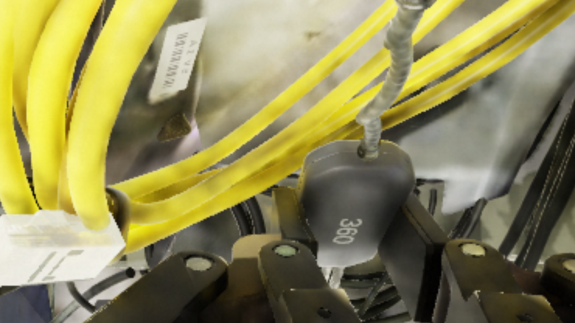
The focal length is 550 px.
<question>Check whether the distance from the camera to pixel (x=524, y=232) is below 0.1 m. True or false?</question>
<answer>false</answer>
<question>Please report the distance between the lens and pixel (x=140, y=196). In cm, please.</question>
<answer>13.5 cm</answer>
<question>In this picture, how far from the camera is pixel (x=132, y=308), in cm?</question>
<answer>9.4 cm</answer>
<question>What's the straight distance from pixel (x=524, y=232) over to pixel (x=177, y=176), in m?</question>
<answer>0.142 m</answer>
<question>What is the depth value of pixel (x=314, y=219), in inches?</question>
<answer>6.0 in</answer>
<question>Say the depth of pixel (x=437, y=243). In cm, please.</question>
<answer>13.1 cm</answer>
